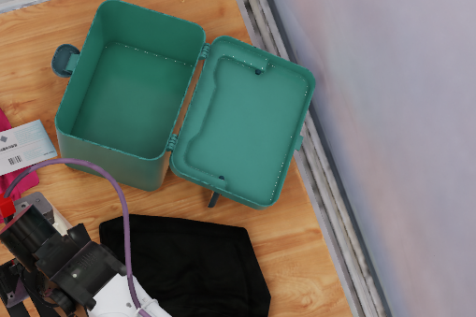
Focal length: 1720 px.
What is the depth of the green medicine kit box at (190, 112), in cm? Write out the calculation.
True span ≈ 35.5 cm
Edge pixels: (51, 69), (300, 147)
Apparent span = √((300 - 51)² + (147 - 69)²) = 261 px
Distance from the camera = focal length × true span / apparent span = 1720 × 35.5 / 261 = 233.9 cm
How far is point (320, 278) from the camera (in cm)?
234.2
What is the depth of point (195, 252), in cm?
233.3
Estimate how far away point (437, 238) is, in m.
2.050
